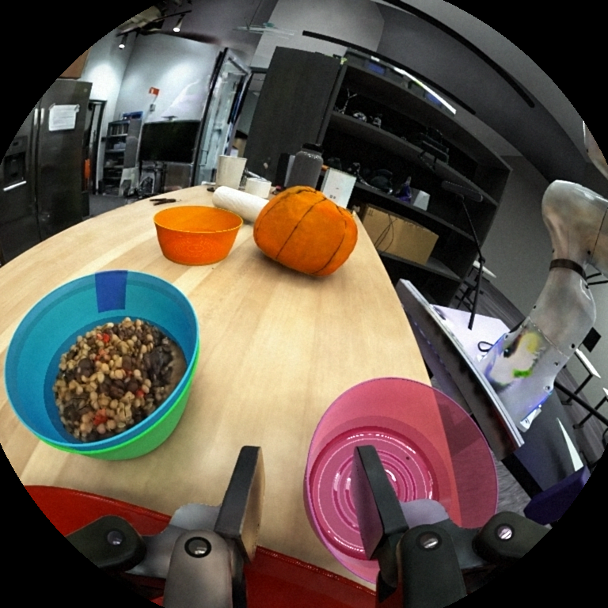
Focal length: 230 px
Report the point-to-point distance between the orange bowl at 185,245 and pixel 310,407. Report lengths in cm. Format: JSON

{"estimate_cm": 21}

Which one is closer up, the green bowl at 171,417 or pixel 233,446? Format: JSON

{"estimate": "green bowl at 171,417"}

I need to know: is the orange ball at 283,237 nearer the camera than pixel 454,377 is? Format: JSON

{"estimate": true}

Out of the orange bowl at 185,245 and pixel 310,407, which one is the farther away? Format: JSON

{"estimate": "orange bowl at 185,245"}

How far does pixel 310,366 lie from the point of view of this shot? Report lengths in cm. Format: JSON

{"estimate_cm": 18}

